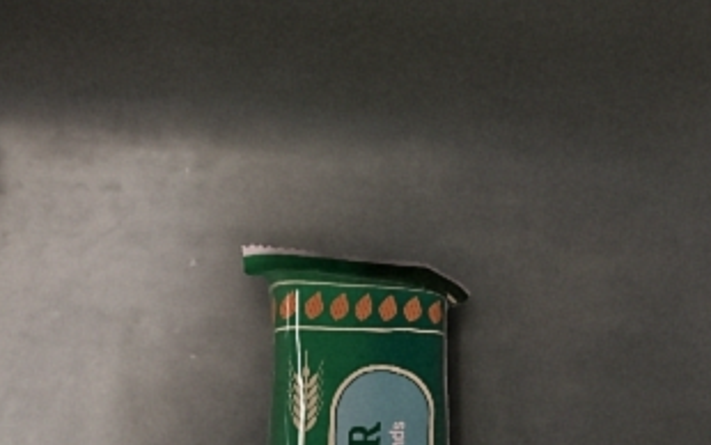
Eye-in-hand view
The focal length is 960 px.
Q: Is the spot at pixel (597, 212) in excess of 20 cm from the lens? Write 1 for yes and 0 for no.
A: 1
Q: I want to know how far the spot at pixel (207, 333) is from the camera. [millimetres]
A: 245 mm.
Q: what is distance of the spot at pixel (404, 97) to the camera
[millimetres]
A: 248 mm.
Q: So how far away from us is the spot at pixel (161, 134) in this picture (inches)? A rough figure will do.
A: 10 in.
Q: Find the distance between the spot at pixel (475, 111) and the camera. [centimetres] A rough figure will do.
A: 25 cm.
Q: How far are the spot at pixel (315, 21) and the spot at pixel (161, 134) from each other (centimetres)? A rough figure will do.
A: 5 cm.
